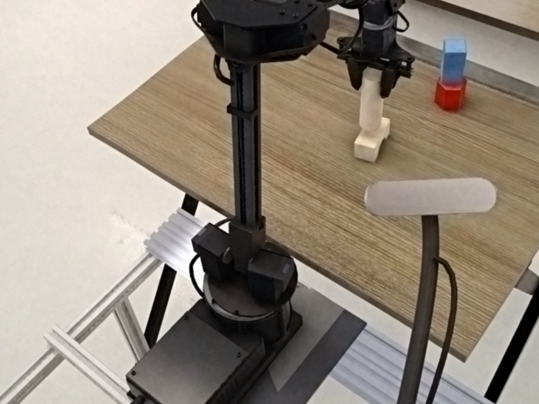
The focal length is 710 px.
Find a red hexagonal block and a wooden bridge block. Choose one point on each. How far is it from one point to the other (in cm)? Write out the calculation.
Red hexagonal block: pixel (444, 92), depth ≈ 102.1 cm
Wooden bridge block: pixel (366, 152), depth ≈ 98.2 cm
Gap in the image plane ≈ 14.6 cm
Depth gap = 102.1 - 98.2 = 3.9 cm
Distance = √(gap in the image plane² + depth gap²) = √(14.6² + 3.9²) = 15.1 cm
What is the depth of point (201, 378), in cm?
71.2
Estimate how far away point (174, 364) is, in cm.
72.6
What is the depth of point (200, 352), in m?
0.73
